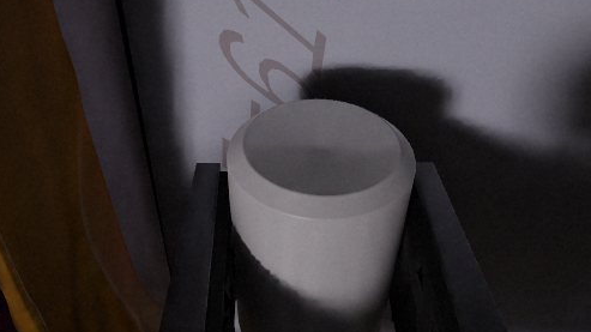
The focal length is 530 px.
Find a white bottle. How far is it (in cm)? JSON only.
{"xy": [303, 254], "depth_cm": 7.1}
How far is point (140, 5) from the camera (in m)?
0.10
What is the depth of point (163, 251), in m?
0.13
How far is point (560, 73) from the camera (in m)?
0.10
